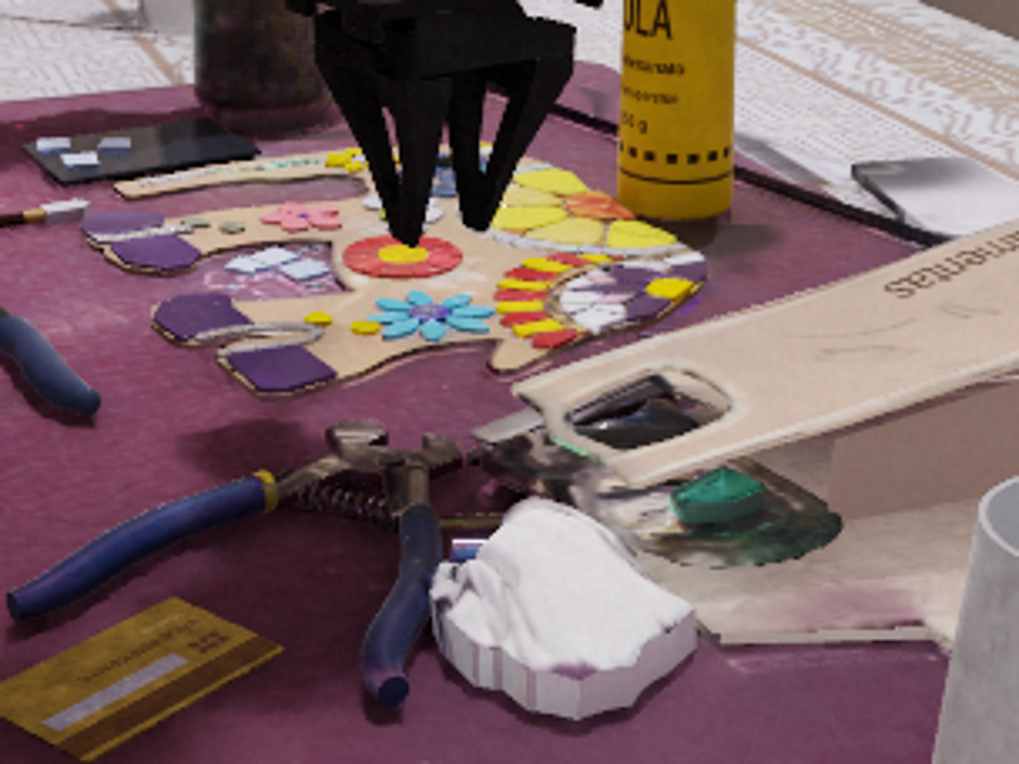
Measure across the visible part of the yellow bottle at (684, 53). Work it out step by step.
True size ~ 5.9 cm
Edge pixels: (620, 52), (737, 54)
Size in the image = sqrt((737 - 620)**2 + (54 - 52)**2) = 117 px
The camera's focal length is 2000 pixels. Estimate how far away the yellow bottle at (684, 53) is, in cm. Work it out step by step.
Distance from the camera = focal length * true size / size in the image = 2000 * 5.9 / 117 = 100.9 cm
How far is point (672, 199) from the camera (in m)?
1.047
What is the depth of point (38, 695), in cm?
63.3
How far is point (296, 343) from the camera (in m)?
0.888
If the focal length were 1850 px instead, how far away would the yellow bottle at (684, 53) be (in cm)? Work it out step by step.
Distance from the camera = focal length * true size / size in the image = 1850 * 5.9 / 117 = 93.3 cm
